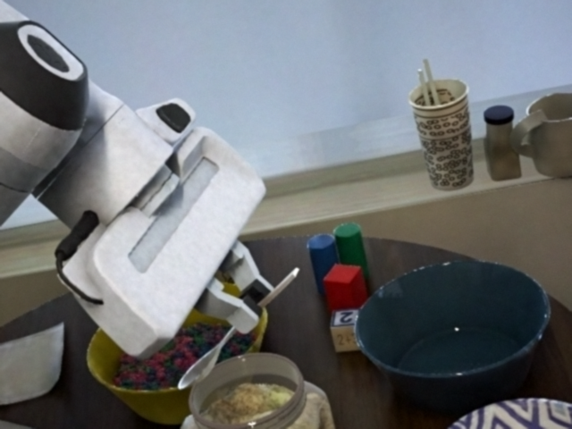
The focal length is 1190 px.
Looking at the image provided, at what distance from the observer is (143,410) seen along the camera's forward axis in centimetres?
109.7

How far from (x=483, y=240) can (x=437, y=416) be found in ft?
2.512

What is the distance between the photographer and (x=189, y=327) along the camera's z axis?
119.4cm

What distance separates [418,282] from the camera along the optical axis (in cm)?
113.8

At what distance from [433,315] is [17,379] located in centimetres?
43.8

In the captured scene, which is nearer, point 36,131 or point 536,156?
point 36,131

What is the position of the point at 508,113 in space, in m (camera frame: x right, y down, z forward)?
(0.321, -0.146, 1.713)

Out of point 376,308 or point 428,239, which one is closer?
point 376,308

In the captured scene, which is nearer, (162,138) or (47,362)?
(162,138)

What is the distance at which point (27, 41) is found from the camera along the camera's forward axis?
2.278 feet

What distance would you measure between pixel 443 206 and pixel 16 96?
115.5 centimetres

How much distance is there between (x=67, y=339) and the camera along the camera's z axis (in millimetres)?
1286

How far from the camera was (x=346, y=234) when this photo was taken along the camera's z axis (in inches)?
48.68

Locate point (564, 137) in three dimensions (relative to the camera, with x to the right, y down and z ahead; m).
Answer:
(0.395, -0.110, 1.682)

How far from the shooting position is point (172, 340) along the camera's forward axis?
1.180 meters

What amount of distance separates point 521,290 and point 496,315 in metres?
0.044

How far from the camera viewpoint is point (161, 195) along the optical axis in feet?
2.589
